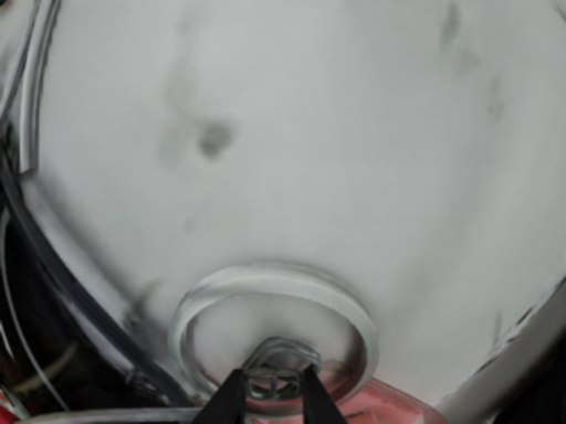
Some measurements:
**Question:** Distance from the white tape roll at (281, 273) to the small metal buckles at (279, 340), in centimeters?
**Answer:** About 3 cm, straight-line.

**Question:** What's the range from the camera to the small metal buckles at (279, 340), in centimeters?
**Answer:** About 8 cm from the camera.

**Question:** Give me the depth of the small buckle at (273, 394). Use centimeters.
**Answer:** 8 cm from the camera.

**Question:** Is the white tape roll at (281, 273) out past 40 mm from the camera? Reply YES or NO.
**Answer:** YES

